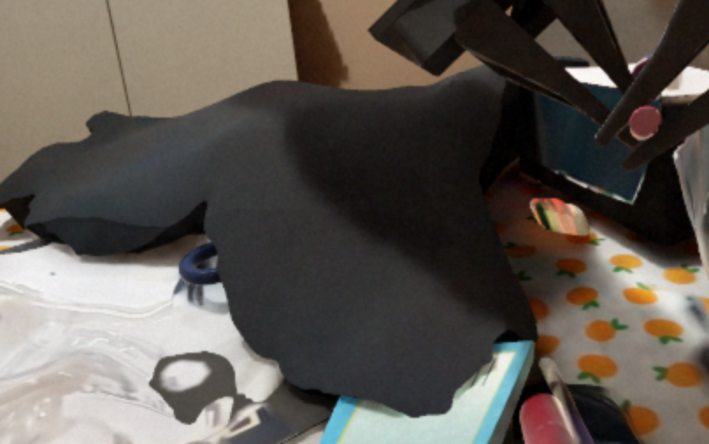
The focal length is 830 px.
Work out whether the black garment at (353, 213) or pixel (557, 418) is the more distant one.
the black garment at (353, 213)

At what distance from the camera does the flat plastic packet at (183, 374) appear?
409mm

What's the straight distance from the flat plastic packet at (183, 374) over to the black garment at (353, 213)?
116mm

Need depth of pixel (416, 214) from the camera.
432mm

From this vantage point, how far off is pixel (422, 332)?
370mm

If I'm looking through this camera, how far away is pixel (207, 186)?
495mm

Estimate, in the real 3D scene, the distance from pixel (422, 332) to pixel (416, 214).
81mm

